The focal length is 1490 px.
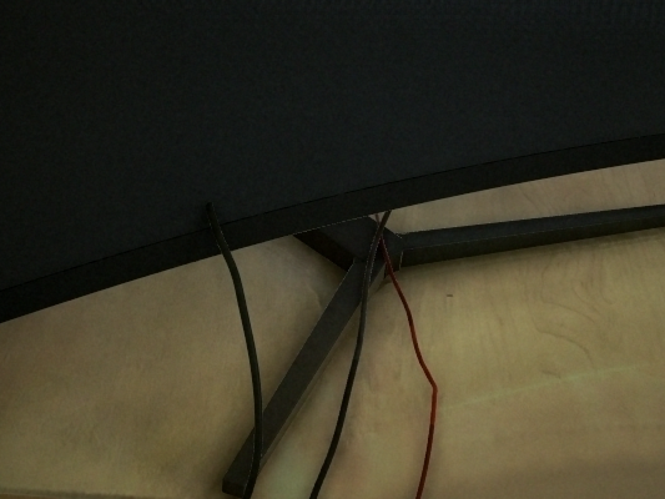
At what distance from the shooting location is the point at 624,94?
106.6 cm

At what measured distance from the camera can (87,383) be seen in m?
1.023

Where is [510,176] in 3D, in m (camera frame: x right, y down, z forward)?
(0.126, -0.052, 1.052)

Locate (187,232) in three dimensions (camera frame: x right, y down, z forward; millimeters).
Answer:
(-90, -10, 922)

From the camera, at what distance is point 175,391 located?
1.026 meters

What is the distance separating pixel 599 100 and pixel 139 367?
37.6cm

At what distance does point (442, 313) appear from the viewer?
3.694 feet

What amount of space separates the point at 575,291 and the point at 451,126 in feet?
0.741

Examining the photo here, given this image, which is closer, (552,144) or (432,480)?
(432,480)

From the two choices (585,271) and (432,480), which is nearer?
(432,480)

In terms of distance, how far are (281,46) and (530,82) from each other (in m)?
0.206

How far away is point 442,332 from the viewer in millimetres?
1107

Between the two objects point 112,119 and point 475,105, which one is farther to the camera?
point 475,105

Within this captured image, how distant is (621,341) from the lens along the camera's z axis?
1.119 metres

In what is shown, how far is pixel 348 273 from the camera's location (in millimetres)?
1124

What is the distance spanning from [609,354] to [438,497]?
211mm

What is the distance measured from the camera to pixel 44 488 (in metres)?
0.939
